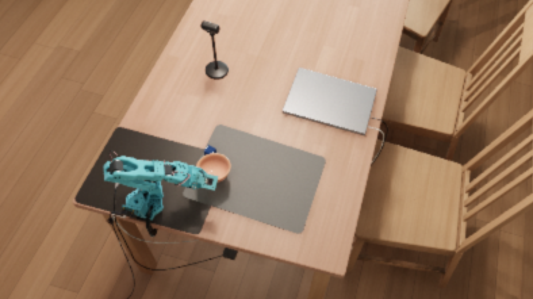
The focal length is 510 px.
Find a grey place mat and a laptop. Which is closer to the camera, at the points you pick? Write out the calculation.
Grey place mat: pixel (259, 183), depth ≈ 163.3 cm
Laptop: pixel (345, 108), depth ≈ 181.7 cm
Comparison: 163.3 < 181.7
Closer: grey place mat
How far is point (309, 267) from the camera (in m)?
1.517
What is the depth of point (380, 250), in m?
2.367
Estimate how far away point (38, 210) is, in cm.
225.7
